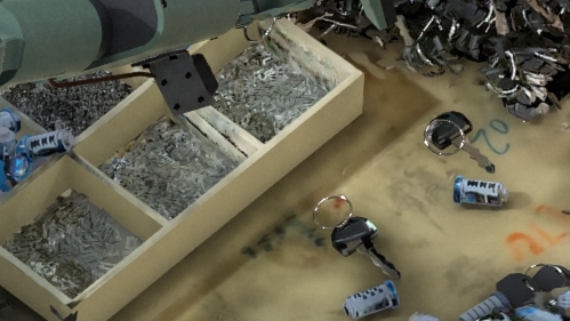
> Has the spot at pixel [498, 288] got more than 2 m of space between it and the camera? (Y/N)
Y
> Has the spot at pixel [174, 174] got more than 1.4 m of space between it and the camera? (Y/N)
Y
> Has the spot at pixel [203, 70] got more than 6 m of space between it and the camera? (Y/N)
N
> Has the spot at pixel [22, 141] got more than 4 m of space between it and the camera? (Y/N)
N
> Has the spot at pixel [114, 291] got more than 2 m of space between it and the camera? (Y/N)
Y
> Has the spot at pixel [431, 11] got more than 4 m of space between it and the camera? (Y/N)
N
